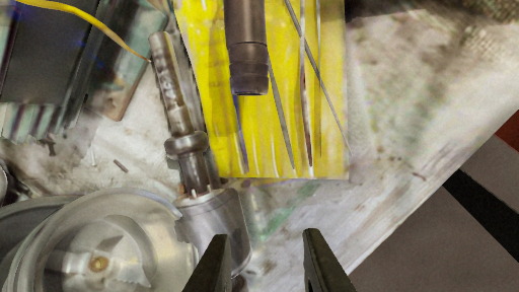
Given the steel motor rotor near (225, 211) and point (69, 30), the closer one to the gripper is the steel motor rotor.
In this image, the needle file near (282, 123) sits on the gripper's right.
Counting only the direction the gripper points, the needle file near (282, 123) is ahead of the jaw tips by 11 cm.
The range from the camera to point (285, 45) is 18 cm.
